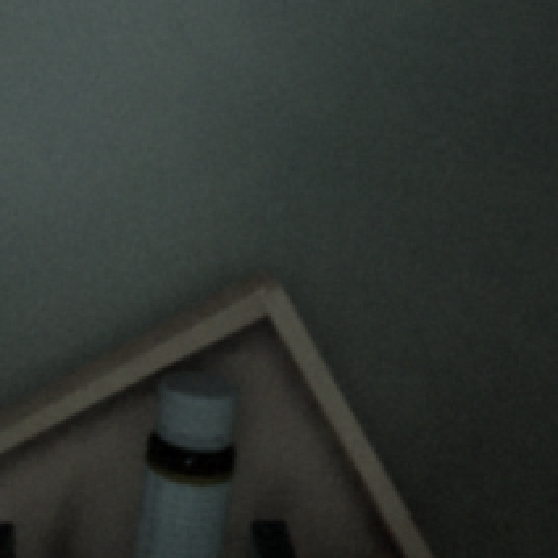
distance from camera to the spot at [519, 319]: 200mm
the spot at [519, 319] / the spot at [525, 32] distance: 82mm
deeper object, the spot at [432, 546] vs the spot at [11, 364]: the spot at [432, 546]
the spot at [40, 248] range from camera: 172mm
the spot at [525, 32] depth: 185mm
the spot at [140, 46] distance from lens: 167mm
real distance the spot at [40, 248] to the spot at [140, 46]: 65mm
